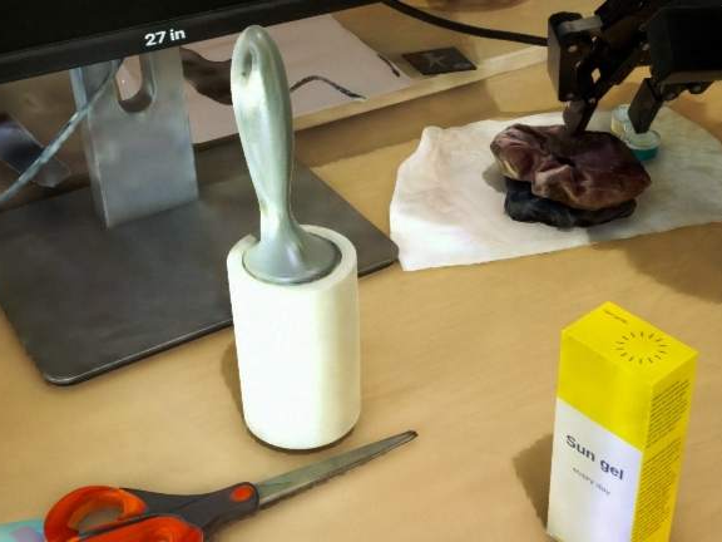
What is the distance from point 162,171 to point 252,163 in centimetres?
26.3

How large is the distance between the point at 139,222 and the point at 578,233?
30.6cm

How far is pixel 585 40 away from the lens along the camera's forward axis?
2.443ft

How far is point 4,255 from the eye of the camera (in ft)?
2.69

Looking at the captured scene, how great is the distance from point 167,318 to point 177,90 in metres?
0.16

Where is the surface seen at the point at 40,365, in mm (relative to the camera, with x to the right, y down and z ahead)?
(-191, 56, 721)

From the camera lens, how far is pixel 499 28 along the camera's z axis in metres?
1.08

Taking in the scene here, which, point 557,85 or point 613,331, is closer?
point 613,331

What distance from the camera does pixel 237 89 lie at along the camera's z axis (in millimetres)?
574

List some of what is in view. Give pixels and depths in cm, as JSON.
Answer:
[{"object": "white lint roller", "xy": [293, 282], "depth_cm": 60.4}]

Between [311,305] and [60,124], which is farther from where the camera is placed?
[60,124]

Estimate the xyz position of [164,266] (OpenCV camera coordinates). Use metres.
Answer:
(-0.130, -0.003, 0.802)

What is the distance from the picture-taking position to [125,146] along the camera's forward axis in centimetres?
81.9

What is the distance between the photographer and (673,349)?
51.9 centimetres

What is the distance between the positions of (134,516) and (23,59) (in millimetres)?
258

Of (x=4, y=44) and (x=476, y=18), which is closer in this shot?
(x=4, y=44)

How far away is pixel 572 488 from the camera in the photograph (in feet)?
1.89

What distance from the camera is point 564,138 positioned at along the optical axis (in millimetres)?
874
